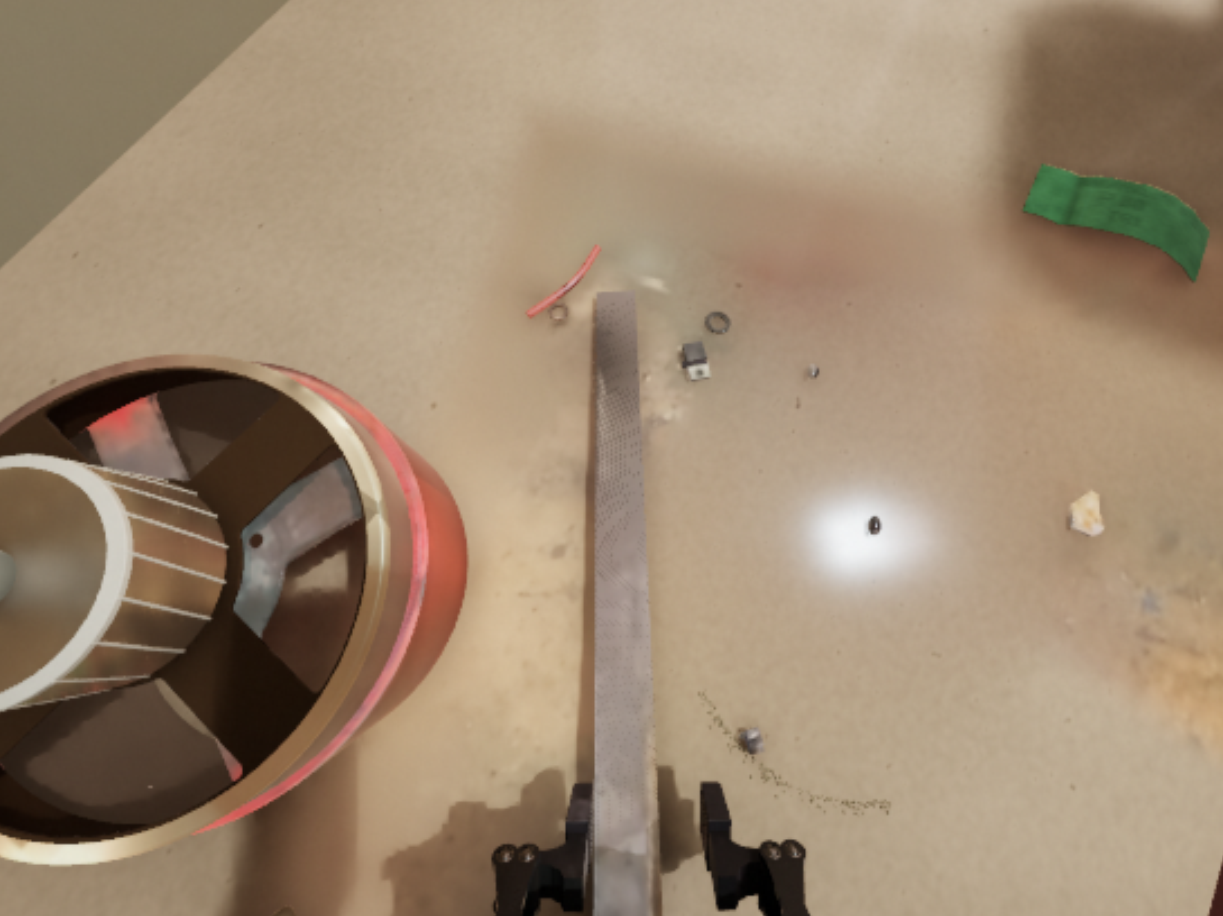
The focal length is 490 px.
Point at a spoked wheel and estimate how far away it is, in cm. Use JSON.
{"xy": [97, 598], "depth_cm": 10.5}
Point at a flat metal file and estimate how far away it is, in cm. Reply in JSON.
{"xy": [633, 816], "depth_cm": 18.1}
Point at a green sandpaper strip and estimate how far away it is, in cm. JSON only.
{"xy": [1143, 207], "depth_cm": 26.0}
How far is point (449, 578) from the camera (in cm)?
18.9
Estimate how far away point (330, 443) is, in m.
0.148
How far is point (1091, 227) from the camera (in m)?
0.262
